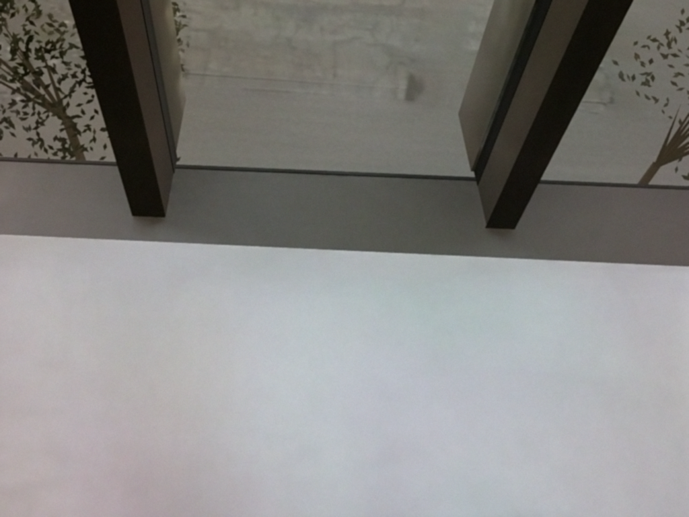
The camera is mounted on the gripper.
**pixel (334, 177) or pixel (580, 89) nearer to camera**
I'd say pixel (580, 89).

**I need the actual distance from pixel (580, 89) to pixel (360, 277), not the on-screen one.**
777 mm or so.

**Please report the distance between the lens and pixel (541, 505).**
Looks like 341 mm.

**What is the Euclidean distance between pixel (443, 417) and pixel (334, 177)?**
About 1045 mm.

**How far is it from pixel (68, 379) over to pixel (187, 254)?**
Straight line: 112 mm.

